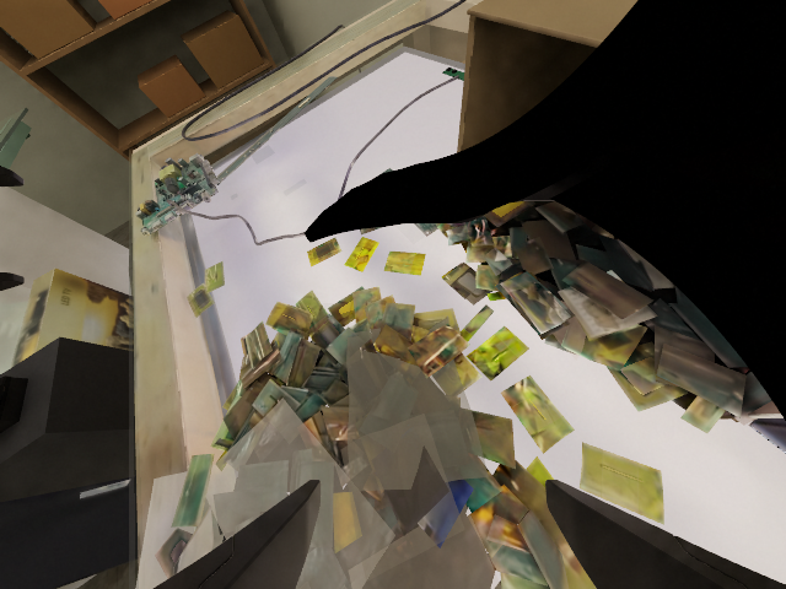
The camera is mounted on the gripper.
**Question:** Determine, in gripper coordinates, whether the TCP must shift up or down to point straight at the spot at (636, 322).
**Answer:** Go up.

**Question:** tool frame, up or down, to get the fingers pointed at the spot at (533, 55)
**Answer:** The gripper should go up.

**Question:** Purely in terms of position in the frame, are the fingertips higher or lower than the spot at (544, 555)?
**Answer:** The fingertips are higher in the frame.

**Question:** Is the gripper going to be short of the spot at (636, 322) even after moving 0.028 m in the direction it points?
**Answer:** yep

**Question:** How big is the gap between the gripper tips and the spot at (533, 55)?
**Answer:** I'd put it at 0.283 m.

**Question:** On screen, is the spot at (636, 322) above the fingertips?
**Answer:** Yep.

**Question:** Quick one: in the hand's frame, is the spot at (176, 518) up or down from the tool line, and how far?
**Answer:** Roughly 0.078 m down.

